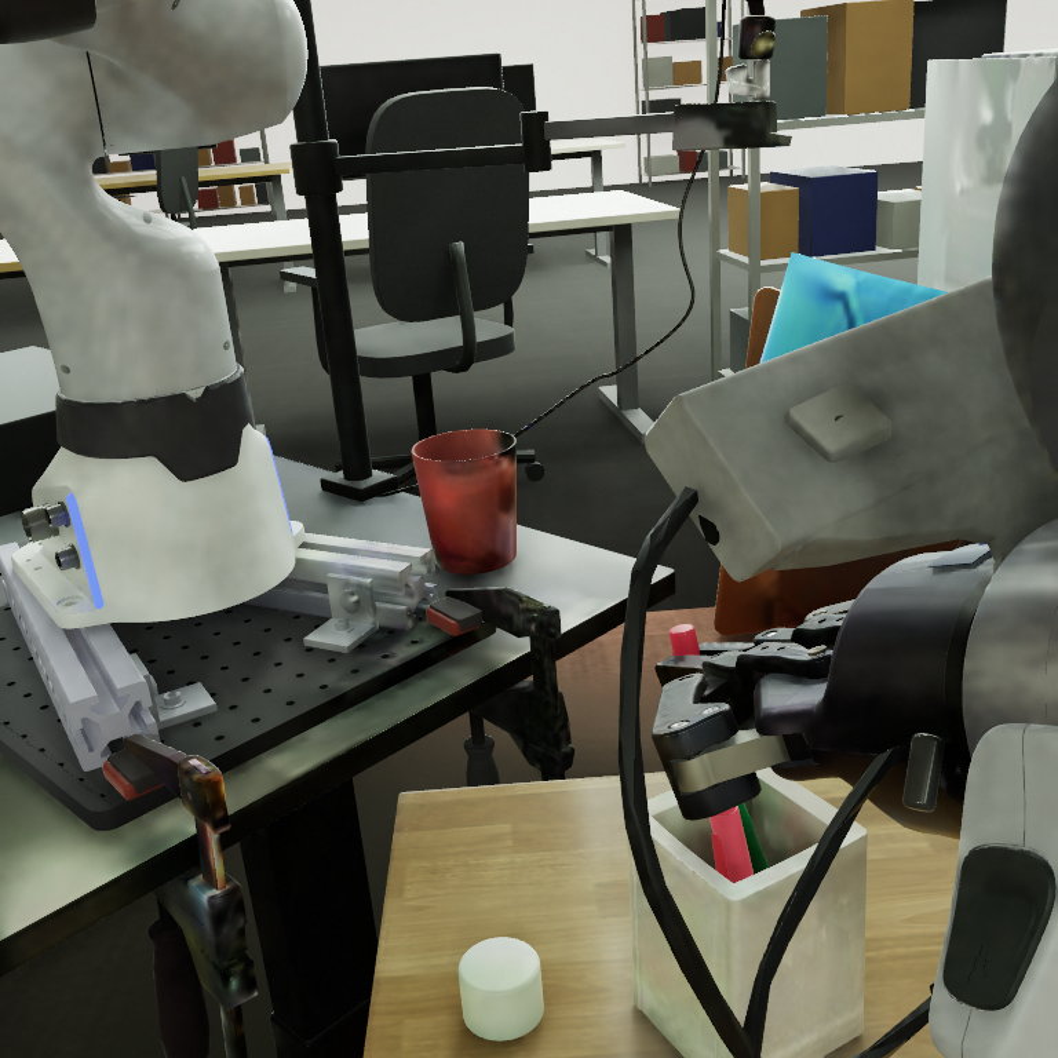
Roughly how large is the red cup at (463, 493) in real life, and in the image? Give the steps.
Real size ≈ 12.1 cm
Endpoints: (463, 429), (463, 574)
Size in the image = 574 - 429 = 145 px
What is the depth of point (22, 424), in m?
1.141
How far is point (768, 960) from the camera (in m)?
0.239
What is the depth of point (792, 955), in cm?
43.5
